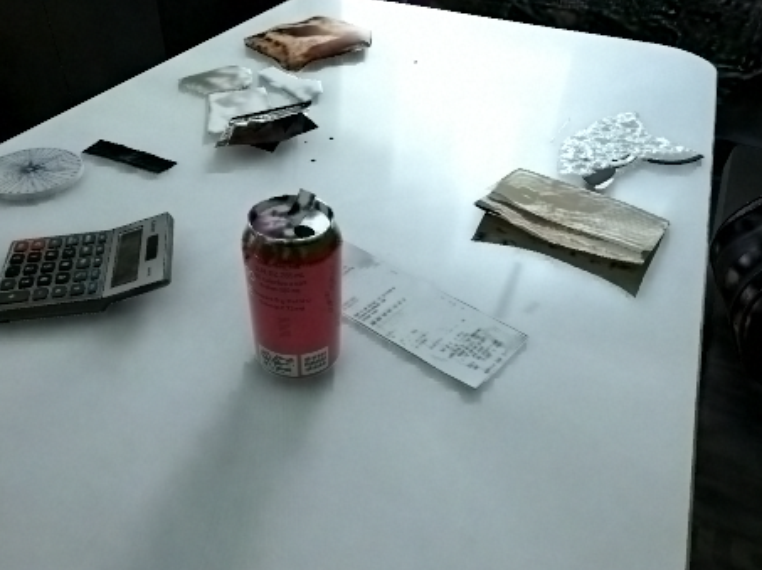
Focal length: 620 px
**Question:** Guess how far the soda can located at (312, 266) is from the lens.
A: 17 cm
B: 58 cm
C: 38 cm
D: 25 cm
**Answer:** C: 38 cm

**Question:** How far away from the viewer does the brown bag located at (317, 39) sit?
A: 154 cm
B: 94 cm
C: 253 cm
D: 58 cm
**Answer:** B: 94 cm

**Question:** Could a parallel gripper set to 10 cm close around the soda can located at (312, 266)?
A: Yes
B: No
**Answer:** A: Yes

